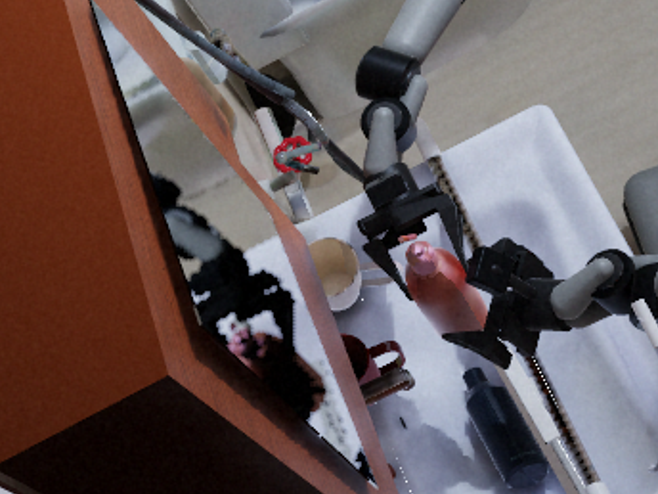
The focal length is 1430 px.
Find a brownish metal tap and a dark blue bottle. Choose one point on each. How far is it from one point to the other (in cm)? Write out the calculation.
Brownish metal tap: at (379, 385), depth ≈ 169.1 cm
Dark blue bottle: at (488, 404), depth ≈ 180.4 cm
Gap in the image plane ≈ 15.7 cm
Depth gap = 180.4 - 169.1 = 11.3 cm
Total distance = √(gap in the image plane² + depth gap²) = √(15.7² + 11.3²) = 19.3 cm
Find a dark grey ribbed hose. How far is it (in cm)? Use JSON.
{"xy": [234, 62], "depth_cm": 165.7}
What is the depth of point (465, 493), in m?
1.774
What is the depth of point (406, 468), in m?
1.749
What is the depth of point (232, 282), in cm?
112.4
